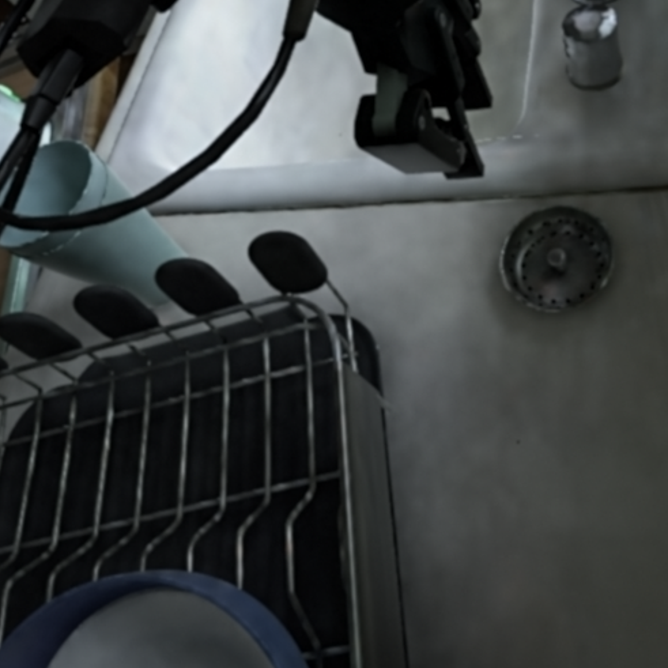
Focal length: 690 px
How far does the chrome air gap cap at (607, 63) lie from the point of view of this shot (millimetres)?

478mm or so.

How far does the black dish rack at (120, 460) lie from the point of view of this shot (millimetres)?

550mm or so.

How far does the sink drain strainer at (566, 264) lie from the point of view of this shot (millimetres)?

464mm or so.

